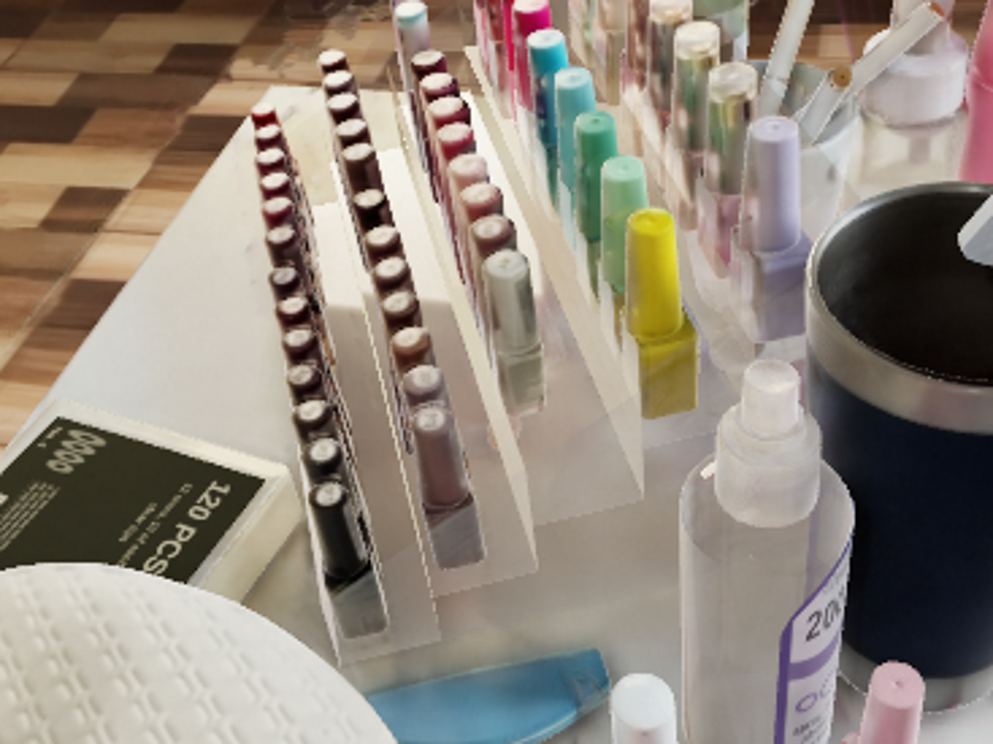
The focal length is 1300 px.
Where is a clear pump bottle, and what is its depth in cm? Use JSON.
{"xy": [786, 599], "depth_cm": 36.6}
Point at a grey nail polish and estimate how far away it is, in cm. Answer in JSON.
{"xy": [510, 374], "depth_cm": 49.0}
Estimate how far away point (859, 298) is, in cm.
41.8
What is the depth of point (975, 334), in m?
0.43
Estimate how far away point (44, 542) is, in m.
0.52
